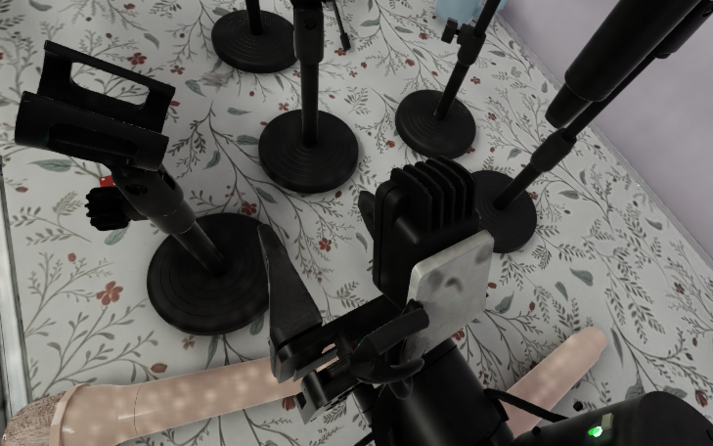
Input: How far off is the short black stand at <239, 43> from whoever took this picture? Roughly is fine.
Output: About 46 centimeters
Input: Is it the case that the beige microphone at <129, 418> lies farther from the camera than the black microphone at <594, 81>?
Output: Yes
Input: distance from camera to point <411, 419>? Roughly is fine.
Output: About 15 centimeters
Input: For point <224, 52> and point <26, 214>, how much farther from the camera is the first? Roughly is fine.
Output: About 9 centimeters
